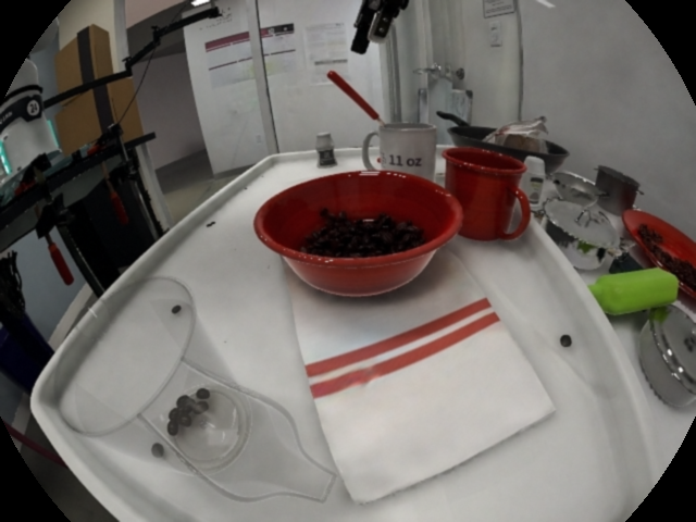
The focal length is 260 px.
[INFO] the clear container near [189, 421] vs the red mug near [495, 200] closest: The clear container.
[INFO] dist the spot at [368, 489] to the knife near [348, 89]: 36.1 centimeters.
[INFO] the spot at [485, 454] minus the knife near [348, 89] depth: -17.5 centimeters.
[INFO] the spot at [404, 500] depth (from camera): 8.4 centimeters.
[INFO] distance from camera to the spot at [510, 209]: 22.3 centimeters.
